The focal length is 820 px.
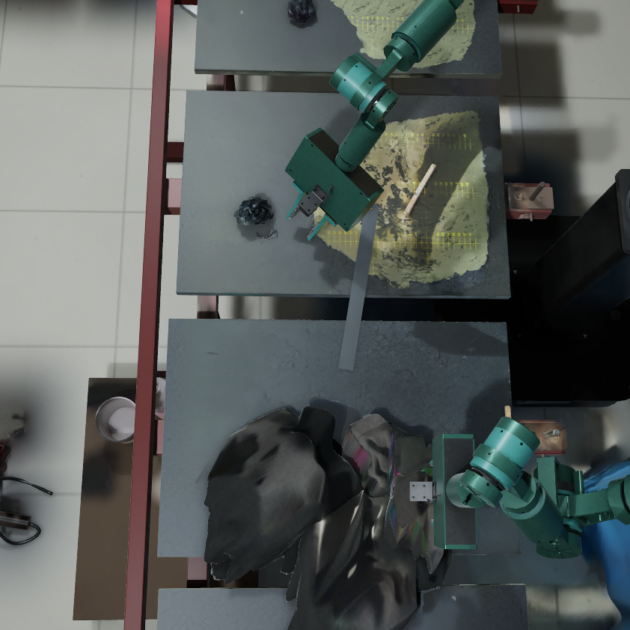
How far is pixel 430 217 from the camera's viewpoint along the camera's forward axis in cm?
150.8

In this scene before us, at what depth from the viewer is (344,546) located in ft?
4.26

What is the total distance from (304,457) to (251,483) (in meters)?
0.10

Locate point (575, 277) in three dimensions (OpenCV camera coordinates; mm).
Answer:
(512, -74, 1608)

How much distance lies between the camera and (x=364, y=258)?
1481mm

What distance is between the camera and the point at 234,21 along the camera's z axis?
159.5 cm

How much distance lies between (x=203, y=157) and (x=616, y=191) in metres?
0.74

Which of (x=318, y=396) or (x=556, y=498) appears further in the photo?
(x=318, y=396)

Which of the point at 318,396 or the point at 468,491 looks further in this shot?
the point at 318,396

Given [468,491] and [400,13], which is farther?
[400,13]

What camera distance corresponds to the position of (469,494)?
1028 millimetres

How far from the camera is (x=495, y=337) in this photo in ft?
4.78

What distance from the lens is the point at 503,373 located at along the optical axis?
1442 millimetres

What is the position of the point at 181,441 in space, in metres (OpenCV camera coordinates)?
(-0.225, 0.212, 1.390)

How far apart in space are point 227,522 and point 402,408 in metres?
0.35

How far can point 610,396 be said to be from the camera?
1939 mm

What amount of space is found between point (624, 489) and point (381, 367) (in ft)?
1.56
